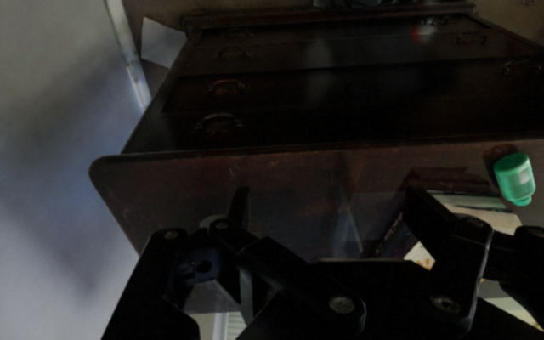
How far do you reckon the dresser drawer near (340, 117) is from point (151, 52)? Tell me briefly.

Around 873 millimetres.

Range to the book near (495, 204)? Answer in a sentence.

The camera is 432 millimetres from the book near (495, 204).

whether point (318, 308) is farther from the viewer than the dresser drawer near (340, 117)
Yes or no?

no

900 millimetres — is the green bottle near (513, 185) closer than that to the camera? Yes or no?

yes

